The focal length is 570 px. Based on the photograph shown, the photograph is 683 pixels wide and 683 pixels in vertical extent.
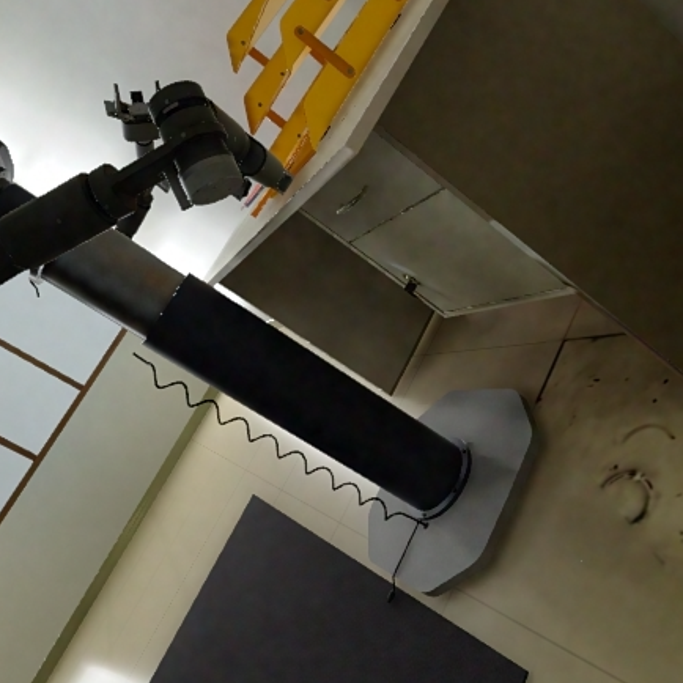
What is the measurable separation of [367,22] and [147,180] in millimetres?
549

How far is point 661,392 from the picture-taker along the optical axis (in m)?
1.039

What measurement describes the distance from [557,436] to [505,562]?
273mm

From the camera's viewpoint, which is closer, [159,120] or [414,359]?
[159,120]

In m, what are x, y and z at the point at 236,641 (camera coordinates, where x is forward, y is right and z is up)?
(1.836, -0.350, -0.985)

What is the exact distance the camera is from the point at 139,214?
4.982 feet

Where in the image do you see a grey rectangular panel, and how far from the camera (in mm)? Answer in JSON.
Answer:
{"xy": [431, 244], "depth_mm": 947}

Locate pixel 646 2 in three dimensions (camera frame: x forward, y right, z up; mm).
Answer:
(997, 503, 565)

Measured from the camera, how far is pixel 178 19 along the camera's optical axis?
159.9 centimetres

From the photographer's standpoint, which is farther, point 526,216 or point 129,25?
point 129,25

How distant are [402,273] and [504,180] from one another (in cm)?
32.2

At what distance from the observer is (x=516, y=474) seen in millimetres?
1162

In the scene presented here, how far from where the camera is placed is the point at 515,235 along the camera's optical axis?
809 mm

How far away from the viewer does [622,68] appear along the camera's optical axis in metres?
0.920

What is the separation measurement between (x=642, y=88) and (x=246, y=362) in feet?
2.677

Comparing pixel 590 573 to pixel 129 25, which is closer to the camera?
pixel 590 573

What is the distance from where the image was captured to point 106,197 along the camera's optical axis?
535 mm

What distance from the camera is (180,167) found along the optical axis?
20.95 inches
